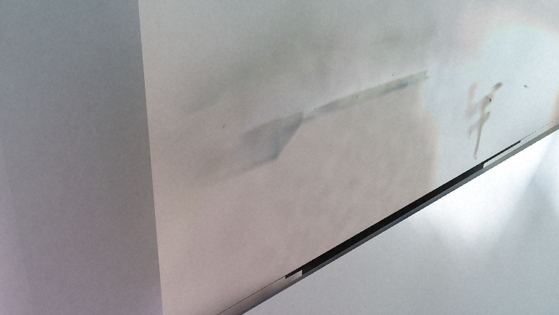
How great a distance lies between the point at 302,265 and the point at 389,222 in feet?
3.088

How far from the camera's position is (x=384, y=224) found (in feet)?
13.631

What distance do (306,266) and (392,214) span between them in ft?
3.046

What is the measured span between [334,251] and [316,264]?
17.2 centimetres

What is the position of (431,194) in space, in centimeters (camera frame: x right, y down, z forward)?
(119.9, 29.1, 454.8)

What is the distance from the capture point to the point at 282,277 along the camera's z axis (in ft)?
11.321

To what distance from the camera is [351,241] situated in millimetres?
3902

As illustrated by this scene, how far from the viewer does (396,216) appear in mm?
4244

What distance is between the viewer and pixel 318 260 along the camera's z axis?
3.677 metres

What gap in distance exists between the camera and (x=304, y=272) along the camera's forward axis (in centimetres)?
360.4

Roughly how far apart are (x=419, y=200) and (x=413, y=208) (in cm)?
8.0

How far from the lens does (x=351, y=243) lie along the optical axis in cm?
390.4

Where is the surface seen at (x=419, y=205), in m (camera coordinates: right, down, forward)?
(1.086, 0.370, 4.462)

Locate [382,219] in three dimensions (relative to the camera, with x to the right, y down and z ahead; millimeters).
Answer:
(735, 444, 4109)

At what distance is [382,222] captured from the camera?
412.4 cm

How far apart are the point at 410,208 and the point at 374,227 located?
0.464m

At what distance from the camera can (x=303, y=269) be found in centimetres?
358.9
